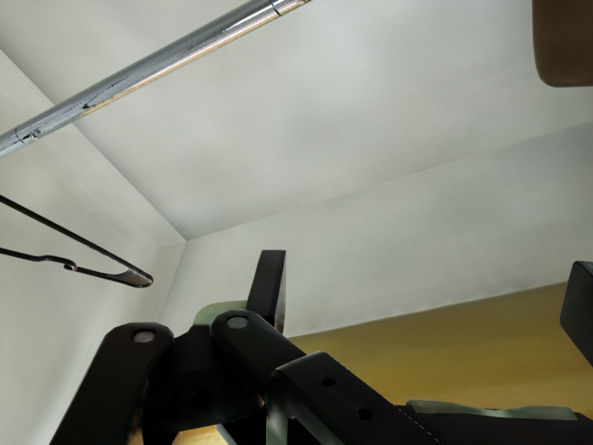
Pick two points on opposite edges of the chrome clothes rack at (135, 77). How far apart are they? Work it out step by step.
Real span ≈ 2.4 cm
Edge pixels: (145, 56), (156, 79)
Span in the image = √((156 - 145)² + (79 - 56)²) = 25 px
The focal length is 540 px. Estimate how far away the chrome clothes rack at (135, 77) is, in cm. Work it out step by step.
Depth = focal length · real span / span in the image = 540 · 2.4 / 25 = 51.8 cm
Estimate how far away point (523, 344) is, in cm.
132.1
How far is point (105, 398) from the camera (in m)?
0.091
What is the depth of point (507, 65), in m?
1.785
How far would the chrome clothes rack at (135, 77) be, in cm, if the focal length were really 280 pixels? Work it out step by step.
Depth = focal length · real span / span in the image = 280 · 2.4 / 25 = 26.9 cm
